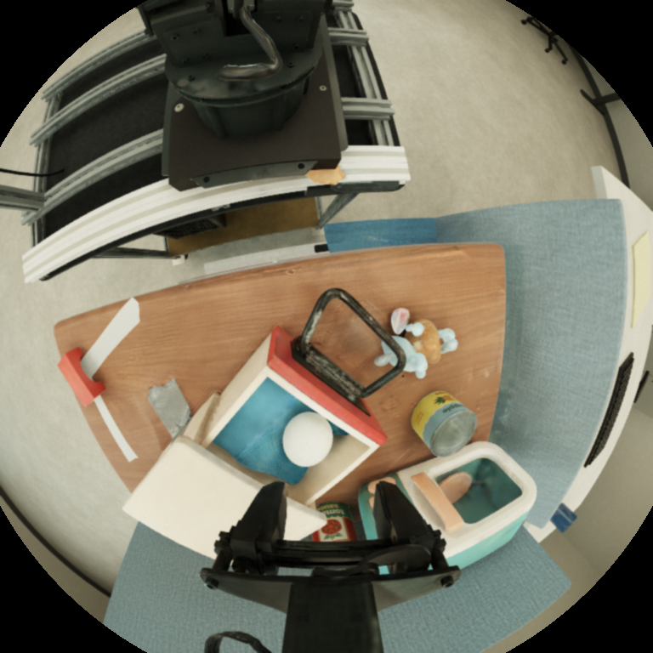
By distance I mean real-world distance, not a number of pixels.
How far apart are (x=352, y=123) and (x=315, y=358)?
26.2 centimetres

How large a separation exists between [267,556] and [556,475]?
0.500m

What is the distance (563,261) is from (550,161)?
1.614 meters

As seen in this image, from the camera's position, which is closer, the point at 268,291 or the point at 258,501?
the point at 258,501

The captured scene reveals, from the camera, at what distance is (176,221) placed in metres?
0.226

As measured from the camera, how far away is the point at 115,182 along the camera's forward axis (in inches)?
7.74

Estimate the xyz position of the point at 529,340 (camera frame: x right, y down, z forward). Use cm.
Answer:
(30.8, 2.1, 30.4)

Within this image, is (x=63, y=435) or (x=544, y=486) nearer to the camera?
(x=544, y=486)

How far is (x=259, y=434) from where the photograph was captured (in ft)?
0.682

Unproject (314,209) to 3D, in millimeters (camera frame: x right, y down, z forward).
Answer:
(-35, -332, 677)

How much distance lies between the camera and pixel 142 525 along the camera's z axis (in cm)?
29.8

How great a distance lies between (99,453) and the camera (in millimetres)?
891

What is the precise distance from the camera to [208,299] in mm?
221

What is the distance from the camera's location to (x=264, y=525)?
85 millimetres

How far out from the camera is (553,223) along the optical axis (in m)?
0.220

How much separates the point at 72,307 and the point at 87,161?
97.9 cm
